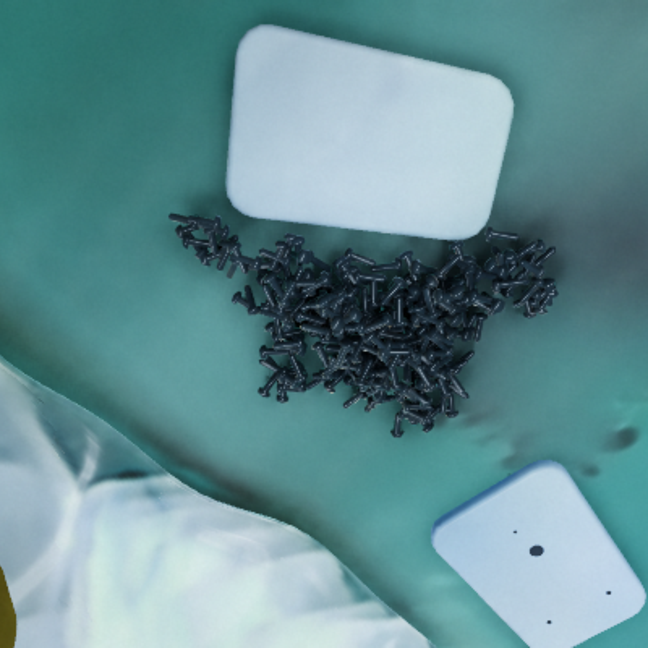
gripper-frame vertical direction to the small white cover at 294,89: up
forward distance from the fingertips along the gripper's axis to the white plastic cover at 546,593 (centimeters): 9.1
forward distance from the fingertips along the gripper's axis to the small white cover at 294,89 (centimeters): 10.1
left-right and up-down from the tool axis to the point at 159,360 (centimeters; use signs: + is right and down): (-5.6, 2.0)
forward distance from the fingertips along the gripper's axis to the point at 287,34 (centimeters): 10.2
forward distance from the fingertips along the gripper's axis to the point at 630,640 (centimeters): 9.3
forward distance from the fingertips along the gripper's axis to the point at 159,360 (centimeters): 10.3
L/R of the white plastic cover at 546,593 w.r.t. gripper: right
